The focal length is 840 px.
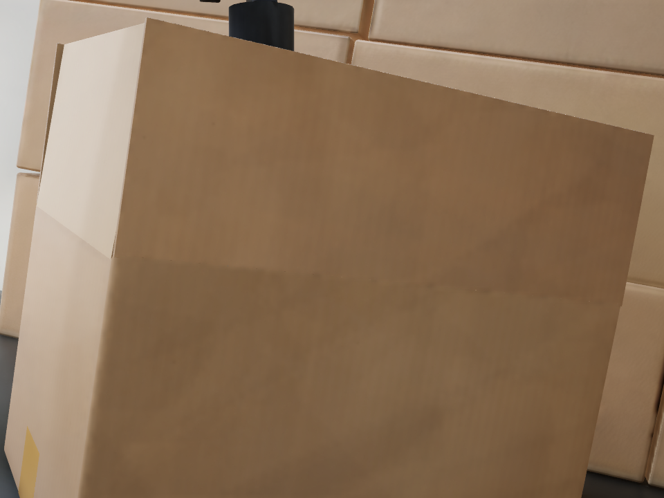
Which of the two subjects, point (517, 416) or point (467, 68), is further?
point (467, 68)

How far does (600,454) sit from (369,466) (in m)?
0.418

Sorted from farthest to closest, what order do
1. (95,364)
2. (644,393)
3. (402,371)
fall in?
(644,393) → (402,371) → (95,364)

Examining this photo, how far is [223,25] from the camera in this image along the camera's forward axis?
90.1 cm

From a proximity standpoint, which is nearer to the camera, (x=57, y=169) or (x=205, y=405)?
(x=205, y=405)

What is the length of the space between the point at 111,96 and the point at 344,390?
0.707 feet

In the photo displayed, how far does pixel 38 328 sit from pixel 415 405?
0.855 feet

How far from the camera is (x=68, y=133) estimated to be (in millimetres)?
558

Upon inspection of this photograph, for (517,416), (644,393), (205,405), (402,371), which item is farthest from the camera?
(644,393)

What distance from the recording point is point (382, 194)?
49.0 cm

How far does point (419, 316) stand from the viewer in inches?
20.30

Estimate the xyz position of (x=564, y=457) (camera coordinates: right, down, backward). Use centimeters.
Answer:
(16.2, 14.5, -59.4)

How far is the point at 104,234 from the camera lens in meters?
0.441

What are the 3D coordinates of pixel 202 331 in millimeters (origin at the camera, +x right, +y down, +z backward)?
(-69, 44, -450)

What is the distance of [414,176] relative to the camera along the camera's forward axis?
1.637 ft

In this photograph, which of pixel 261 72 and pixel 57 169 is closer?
pixel 261 72

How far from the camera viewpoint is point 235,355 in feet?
1.514

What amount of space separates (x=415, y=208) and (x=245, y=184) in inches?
4.33

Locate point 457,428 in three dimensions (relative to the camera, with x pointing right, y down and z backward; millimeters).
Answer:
(80, 115, -544)

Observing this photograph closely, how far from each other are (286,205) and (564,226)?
0.666 feet

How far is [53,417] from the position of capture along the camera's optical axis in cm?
50.3

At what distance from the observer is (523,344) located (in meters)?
0.559

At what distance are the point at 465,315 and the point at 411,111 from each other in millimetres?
134
